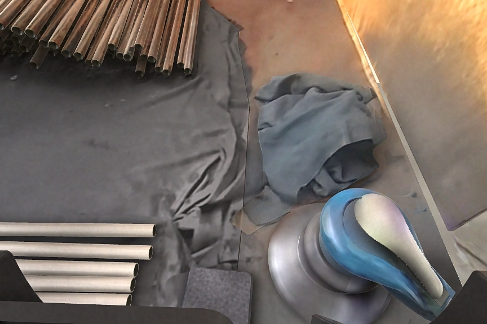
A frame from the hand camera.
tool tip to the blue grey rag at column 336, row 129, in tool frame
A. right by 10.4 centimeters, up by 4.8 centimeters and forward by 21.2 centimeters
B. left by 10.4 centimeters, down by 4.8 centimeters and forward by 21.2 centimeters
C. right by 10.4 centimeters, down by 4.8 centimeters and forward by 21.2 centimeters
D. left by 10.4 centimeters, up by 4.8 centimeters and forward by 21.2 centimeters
A. right by 10.4 centimeters, up by 4.8 centimeters and forward by 21.2 centimeters
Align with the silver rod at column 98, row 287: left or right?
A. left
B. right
A. left
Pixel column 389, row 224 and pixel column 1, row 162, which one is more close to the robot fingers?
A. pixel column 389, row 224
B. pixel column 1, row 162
A. pixel column 389, row 224
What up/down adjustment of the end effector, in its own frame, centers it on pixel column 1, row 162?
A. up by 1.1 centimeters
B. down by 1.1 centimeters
A. up by 1.1 centimeters
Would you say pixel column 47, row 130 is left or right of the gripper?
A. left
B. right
A. left
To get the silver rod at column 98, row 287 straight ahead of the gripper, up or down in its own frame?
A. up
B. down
B. down
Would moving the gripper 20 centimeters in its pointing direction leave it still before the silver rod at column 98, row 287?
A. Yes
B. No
B. No
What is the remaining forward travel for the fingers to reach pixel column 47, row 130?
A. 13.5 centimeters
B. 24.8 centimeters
B. 24.8 centimeters
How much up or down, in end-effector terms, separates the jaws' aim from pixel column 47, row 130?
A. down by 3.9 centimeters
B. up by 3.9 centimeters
B. up by 3.9 centimeters
